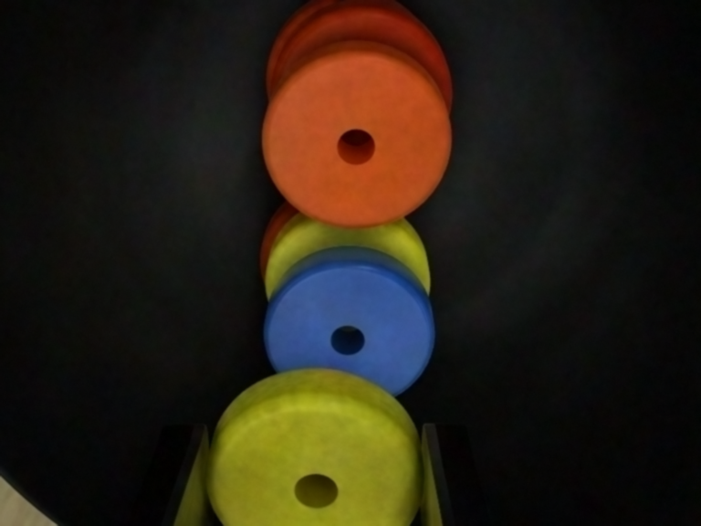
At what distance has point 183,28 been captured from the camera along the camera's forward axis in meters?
0.177

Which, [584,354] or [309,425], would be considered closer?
[309,425]

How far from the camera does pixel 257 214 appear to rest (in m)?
0.199

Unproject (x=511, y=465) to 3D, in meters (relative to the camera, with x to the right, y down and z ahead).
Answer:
(0.039, 0.049, 0.195)

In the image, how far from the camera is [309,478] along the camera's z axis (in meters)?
0.143

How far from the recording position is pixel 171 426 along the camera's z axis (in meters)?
0.134

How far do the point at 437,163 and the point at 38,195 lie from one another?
8.5 cm

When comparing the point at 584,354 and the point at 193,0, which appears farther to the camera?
the point at 584,354

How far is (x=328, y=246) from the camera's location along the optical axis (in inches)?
7.00

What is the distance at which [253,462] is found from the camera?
13.3 centimetres

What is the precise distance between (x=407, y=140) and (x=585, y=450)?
8.6cm

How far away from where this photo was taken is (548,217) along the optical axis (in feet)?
0.649

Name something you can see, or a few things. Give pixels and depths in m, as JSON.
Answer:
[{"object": "orange disc", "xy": [305, 149], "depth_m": 0.158}, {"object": "blue disc", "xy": [394, 331], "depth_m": 0.175}]

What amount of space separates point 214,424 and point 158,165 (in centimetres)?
6.4

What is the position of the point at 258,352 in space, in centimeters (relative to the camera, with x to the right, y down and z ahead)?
(-2.4, 2.3, 20.9)

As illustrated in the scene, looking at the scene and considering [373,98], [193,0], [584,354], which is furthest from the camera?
[584,354]

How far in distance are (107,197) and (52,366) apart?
0.040 meters

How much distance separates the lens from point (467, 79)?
0.602 ft
